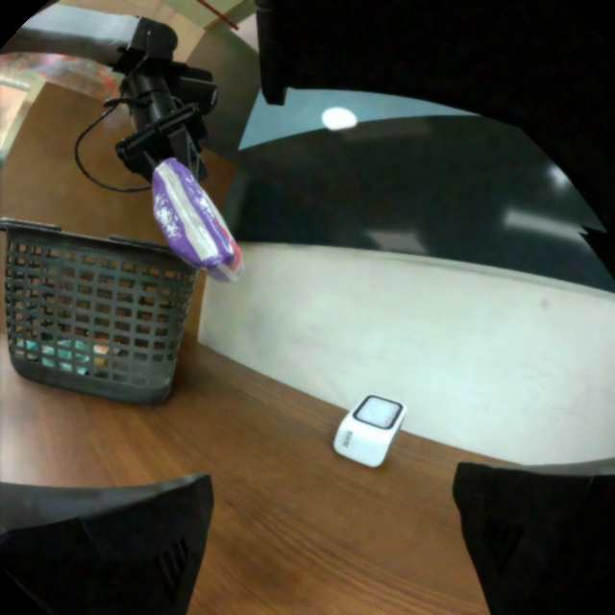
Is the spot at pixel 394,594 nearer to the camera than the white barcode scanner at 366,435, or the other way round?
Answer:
the spot at pixel 394,594
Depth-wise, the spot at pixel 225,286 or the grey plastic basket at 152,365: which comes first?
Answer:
the grey plastic basket at 152,365
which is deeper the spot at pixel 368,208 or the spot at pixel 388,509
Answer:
the spot at pixel 368,208
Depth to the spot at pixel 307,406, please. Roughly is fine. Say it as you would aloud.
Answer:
sixty centimetres
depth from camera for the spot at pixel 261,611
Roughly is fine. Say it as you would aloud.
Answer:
twelve centimetres
